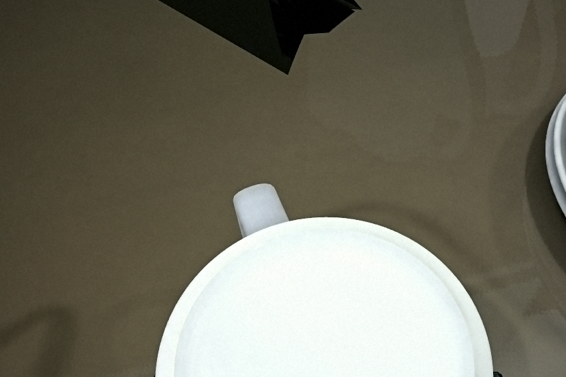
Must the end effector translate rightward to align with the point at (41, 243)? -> no
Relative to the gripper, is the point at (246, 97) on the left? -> yes
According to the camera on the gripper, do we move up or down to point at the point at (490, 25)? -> up
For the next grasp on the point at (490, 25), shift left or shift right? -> right
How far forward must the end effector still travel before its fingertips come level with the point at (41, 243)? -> 0.100 meters
